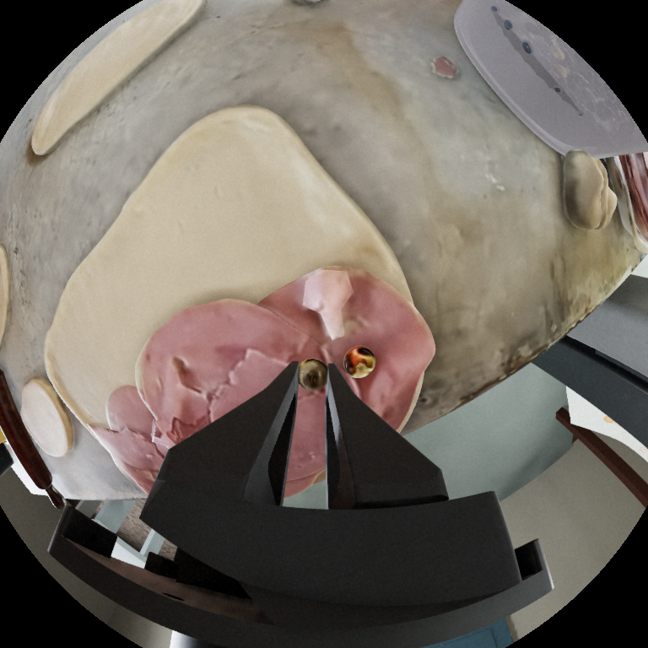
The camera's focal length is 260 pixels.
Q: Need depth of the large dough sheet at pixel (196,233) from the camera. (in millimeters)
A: About 127 mm.
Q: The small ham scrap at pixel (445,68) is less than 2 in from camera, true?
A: no
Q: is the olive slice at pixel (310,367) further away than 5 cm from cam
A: yes
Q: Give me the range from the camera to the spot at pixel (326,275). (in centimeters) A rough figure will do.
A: Estimated at 13 cm.
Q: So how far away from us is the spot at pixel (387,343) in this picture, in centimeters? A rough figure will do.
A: Somewhere near 14 cm.
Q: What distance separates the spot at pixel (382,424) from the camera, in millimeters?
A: The camera is 61 mm from the spot at pixel (382,424).
